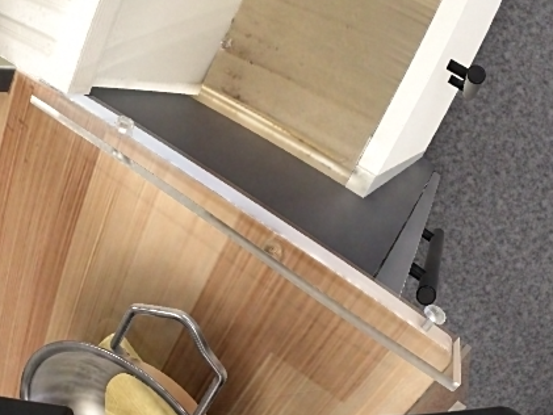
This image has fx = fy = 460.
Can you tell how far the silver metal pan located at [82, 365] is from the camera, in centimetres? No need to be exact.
Maybe 16 centimetres.
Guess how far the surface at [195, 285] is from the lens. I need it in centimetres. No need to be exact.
15 centimetres, roughly.
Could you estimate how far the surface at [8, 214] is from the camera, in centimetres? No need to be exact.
That's 19 centimetres.
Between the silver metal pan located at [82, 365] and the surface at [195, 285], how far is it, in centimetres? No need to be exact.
My estimate is 6 centimetres.
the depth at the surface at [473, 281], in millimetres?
682 millimetres from the camera.
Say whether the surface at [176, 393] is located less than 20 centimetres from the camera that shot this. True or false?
true
